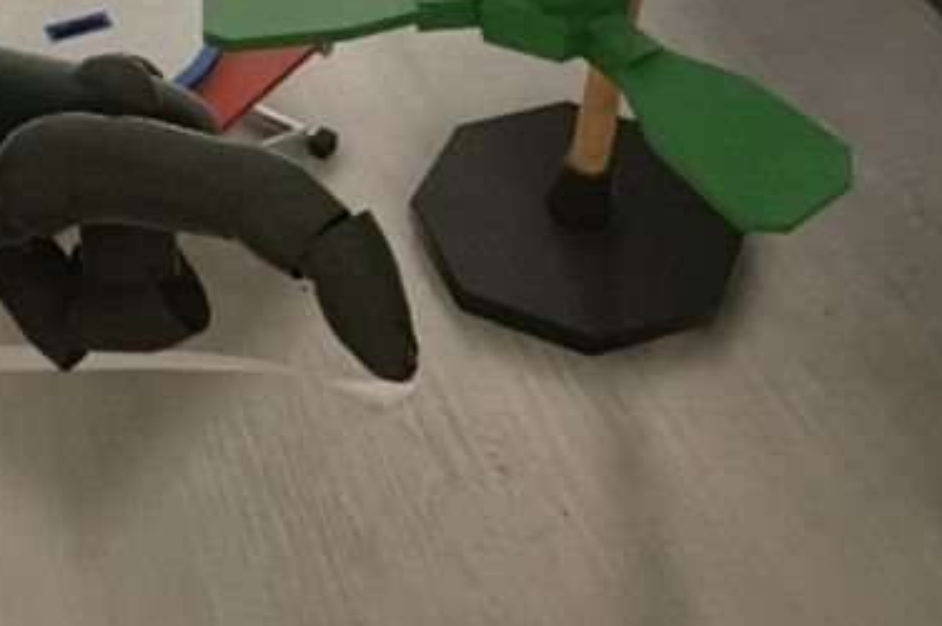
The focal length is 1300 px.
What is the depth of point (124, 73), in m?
0.319
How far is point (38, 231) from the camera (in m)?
0.307
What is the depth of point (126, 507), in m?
0.509
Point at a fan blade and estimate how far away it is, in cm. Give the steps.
Position in the image: (775, 159)
Endpoints: (581, 45), (825, 207)
Apparent size = sqrt((825 - 581)^2 + (207 - 45)^2) = 293 px
Real size ≈ 8.3 cm
Depth = focal length * real size / apparent size = 1300 * 8.3 / 293 = 36.8 cm
